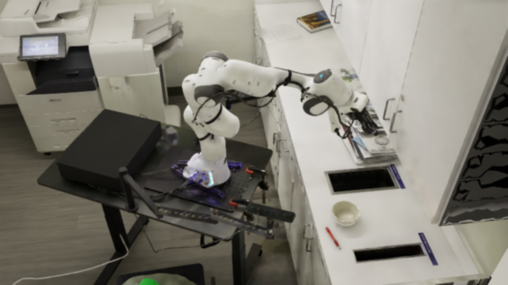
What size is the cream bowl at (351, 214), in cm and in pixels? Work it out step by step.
Physical size ≈ 12.9 cm
Edges: (332, 207), (357, 219)
Size in pixels = √((357 − 332)² + (219 − 207)²) = 28 px
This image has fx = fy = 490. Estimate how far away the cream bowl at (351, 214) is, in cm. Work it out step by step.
Distance from the camera = focal length × physical size ÷ size in pixels = 490 × 12.9 ÷ 28 = 225.8 cm
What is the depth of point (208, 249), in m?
3.186
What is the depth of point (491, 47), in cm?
123.2
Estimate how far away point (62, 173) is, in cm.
233.3
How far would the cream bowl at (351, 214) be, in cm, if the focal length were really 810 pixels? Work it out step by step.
Distance from the camera = focal length × physical size ÷ size in pixels = 810 × 12.9 ÷ 28 = 373.2 cm
